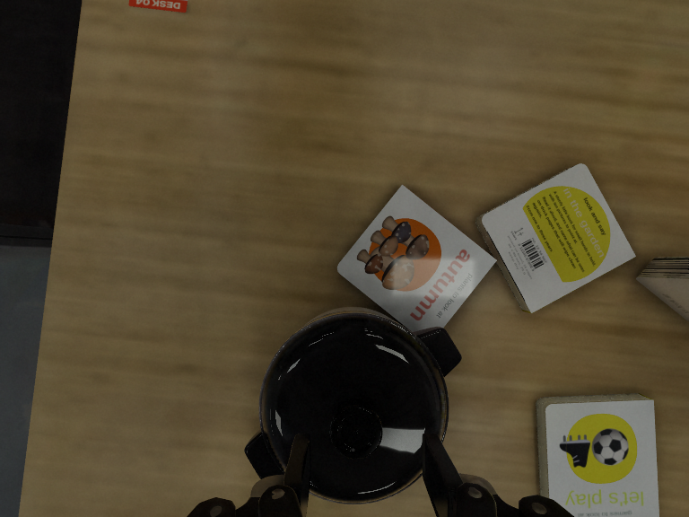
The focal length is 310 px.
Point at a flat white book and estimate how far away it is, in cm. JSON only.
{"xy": [431, 280], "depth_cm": 25.6}
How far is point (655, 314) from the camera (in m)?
0.269
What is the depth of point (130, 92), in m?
0.270
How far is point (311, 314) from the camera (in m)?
0.268
